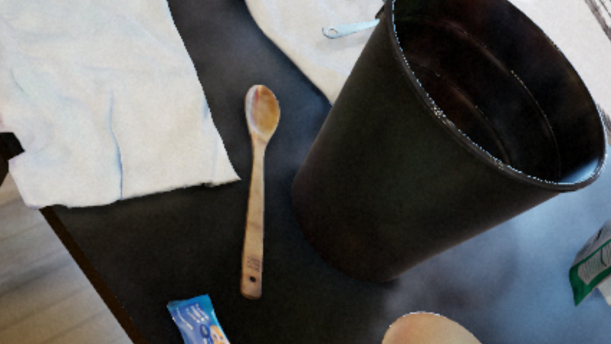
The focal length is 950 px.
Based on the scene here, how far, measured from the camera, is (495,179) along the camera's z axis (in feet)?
2.842

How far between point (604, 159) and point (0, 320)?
3.652 feet

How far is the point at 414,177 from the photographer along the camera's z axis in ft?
2.959

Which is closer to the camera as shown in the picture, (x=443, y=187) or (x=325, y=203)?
(x=443, y=187)

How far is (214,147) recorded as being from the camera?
102.5cm

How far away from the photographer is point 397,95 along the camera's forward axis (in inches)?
34.50

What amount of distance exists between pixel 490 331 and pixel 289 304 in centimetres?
28.1

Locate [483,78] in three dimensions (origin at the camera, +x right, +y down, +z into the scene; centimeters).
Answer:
(20.3, -10.6, 108.2)

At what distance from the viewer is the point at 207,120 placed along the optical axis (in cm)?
104.3

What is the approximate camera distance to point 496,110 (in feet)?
3.561

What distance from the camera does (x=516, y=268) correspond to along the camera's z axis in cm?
122.8

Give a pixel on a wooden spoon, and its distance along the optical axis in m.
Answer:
[265,105], 1.142 m

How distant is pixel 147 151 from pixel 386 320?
1.050ft

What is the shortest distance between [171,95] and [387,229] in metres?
0.276

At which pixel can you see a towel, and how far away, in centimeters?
[36, 49], 95.6 centimeters

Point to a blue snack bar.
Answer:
[197,338]

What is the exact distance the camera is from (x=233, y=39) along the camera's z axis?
3.915 feet

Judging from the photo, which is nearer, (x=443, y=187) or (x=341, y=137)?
(x=443, y=187)

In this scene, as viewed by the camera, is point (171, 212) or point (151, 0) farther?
point (151, 0)

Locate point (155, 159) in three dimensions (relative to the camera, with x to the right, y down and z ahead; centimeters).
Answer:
(-15.3, -1.3, 97.1)

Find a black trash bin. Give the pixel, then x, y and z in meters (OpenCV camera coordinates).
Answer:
(467, 105), at (0.188, -0.076, 1.101)
